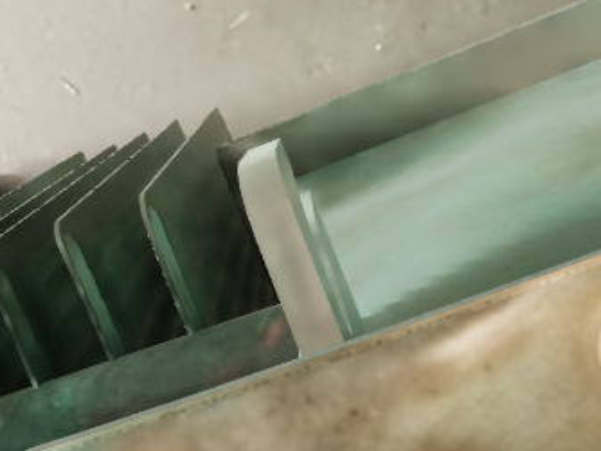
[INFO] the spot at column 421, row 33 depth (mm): 1153
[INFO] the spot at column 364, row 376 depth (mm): 155
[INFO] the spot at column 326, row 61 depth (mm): 1159
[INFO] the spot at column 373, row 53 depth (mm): 1157
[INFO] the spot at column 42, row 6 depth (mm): 1128
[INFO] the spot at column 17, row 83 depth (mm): 1153
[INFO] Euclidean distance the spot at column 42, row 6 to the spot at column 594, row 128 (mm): 917
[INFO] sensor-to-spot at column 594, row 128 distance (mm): 433
